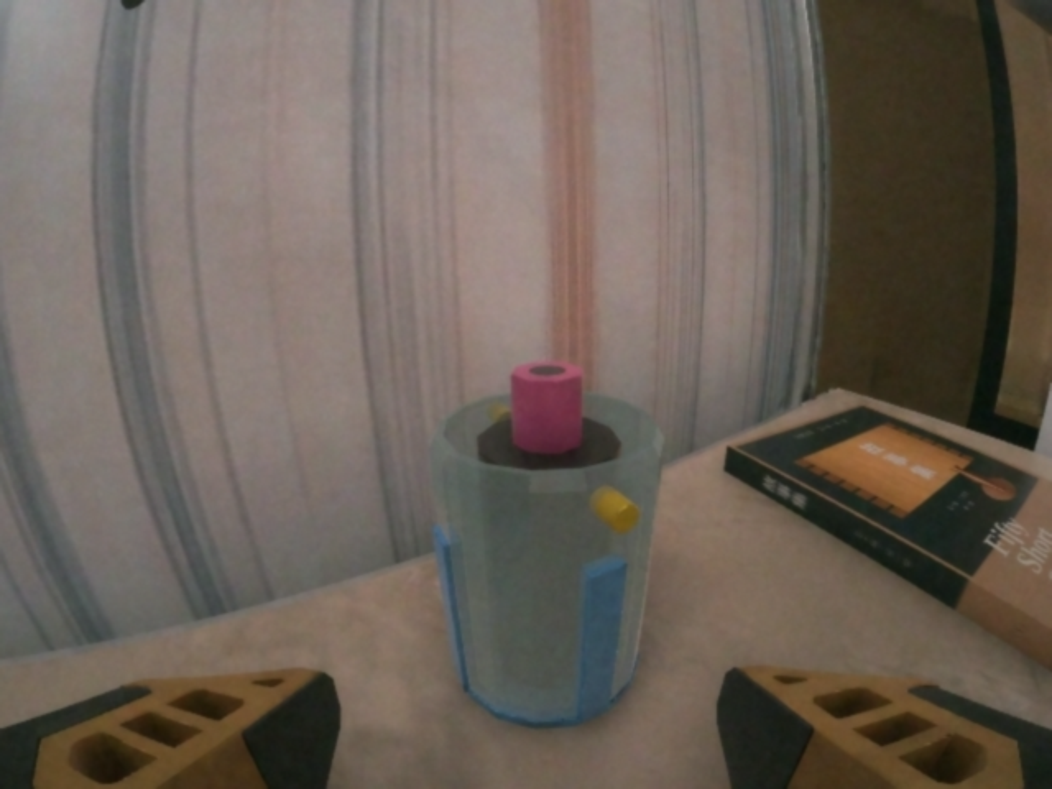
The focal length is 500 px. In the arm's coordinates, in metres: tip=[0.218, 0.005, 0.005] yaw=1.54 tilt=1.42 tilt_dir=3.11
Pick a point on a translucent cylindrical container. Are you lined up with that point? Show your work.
Translucent cylindrical container: pixel (512, 535)
Going straight down, the gripper lands at: (528, 785)
Error right in the image ≈ -0.003 m
Error up in the image ≈ 0.019 m
Image right, in the arm's axes = (cos(yaw), sin(yaw)) = (cos(1.54), sin(1.54)) = (0.031, 1.000)
Image up, in the arm's axes = (-sin(yaw), cos(yaw)) = (-1.000, 0.031)
Move = error right · image right + error up · image up = -0.003 · (0.031, 1.000) + 0.019 · (-1.000, 0.031) = (-0.019, -0.002) m
Goal = tip + move = (0.218, 0.005) + (-0.019, -0.002) = (0.199, 0.003) m
Distance to move = √((-0.019)² + (-0.002)²) = 0.019 m
Lined up (within 0.02 m)? 0.019 < 0.02, so yes
